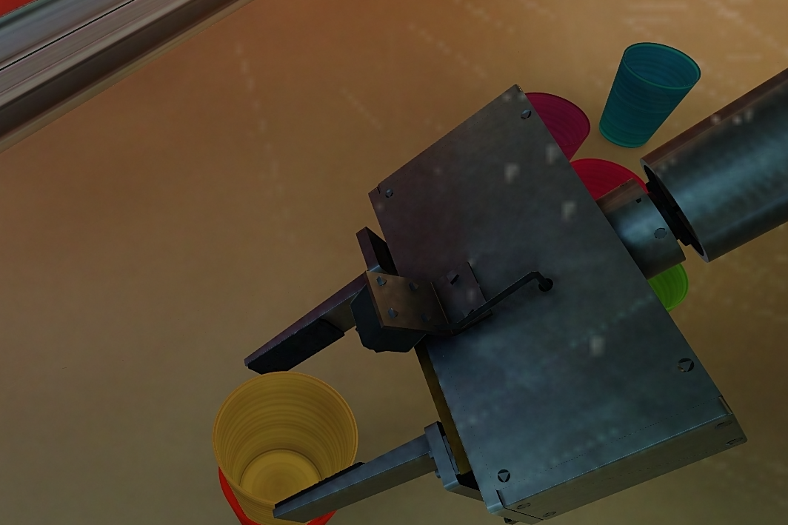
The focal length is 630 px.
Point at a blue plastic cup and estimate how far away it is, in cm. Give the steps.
Location: (659, 75)
Opposite edges: (616, 72), (668, 115)
Size in the image = sqrt((668 - 616)**2 + (115 - 72)**2) = 67 px
True size ~ 6.9 cm
Depth = focal length * true size / size in the image = 630 * 6.9 / 67 = 64.9 cm
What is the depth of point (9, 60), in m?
0.608
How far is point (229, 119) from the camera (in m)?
0.651
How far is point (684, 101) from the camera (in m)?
0.727
